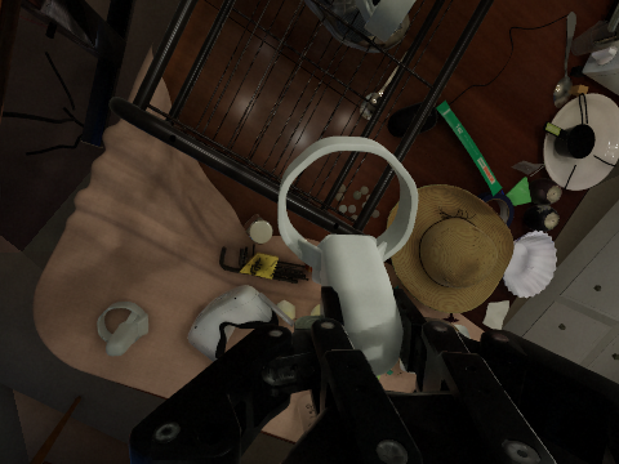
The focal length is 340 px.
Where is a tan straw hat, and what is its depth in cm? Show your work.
Location: (437, 250)
Edges: (432, 308), (474, 196)
Size in pixels = √((474 − 432)² + (308 − 196)²) = 120 px
Real size ≈ 26.9 cm
Depth = focal length × real size ÷ size in pixels = 340 × 26.9 ÷ 120 = 76.2 cm
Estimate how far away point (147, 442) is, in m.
0.071
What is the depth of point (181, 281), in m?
0.728
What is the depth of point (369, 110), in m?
0.714
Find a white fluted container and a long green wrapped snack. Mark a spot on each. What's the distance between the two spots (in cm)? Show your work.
White fluted container: at (538, 261), depth ≈ 85.5 cm
Long green wrapped snack: at (472, 151), depth ≈ 74.0 cm
Difference across the image ≈ 33.5 cm
Depth difference = 85.5 − 74.0 = 11.5 cm
Straight-line distance = √(difference across the image² + depth difference²) = √(33.5² + 11.5²) = 35.4 cm
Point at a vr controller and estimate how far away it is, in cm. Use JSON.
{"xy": [379, 333], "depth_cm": 13.4}
